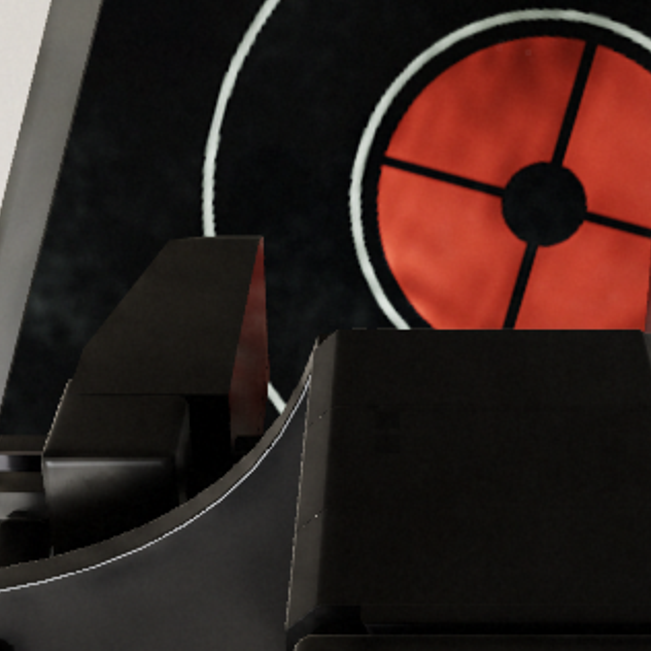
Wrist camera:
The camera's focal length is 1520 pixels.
- How far is pixel (69, 588) from me, looking through this camera?
- 13.8 cm
- Compute the depth of pixel (295, 99) in camera coordinates.
- 23.9 cm
- Can you tell how far pixel (75, 124) is from the camera?
- 24.1 cm
- What's the distance from my viewpoint to pixel (520, 336)?
- 12.1 cm
- What depth does the camera see pixel (388, 36) at?
- 23.6 cm
- whether pixel (645, 505) is farther from the viewer than pixel (439, 145)
- nope
